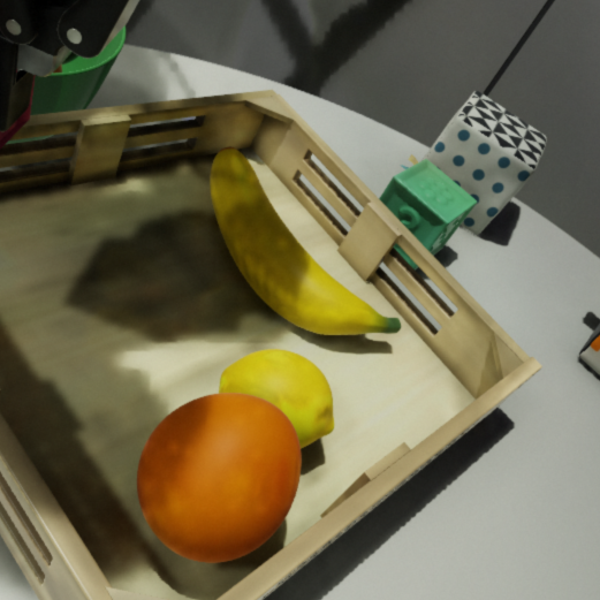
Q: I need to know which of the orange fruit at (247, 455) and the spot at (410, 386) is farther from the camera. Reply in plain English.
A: Of the orange fruit at (247, 455) and the spot at (410, 386), the one farther from the camera is the spot at (410, 386).
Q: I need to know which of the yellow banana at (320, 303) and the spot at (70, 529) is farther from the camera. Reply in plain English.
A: Of the yellow banana at (320, 303) and the spot at (70, 529), the one farther from the camera is the yellow banana at (320, 303).
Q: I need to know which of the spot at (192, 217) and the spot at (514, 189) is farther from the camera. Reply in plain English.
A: Of the spot at (192, 217) and the spot at (514, 189), the one farther from the camera is the spot at (514, 189).
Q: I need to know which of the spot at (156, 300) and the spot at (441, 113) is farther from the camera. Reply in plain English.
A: Of the spot at (156, 300) and the spot at (441, 113), the one farther from the camera is the spot at (441, 113).
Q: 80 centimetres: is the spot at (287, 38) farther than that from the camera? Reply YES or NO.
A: YES
